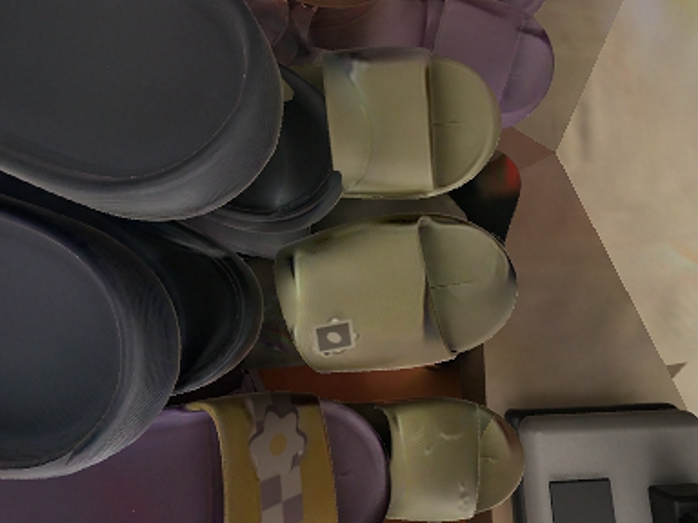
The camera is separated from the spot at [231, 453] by 19.8 cm.
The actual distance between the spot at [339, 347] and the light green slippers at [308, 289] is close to 4.0 cm.
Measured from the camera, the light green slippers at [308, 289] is 22.1 cm away.
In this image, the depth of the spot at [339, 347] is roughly 23.0 cm.
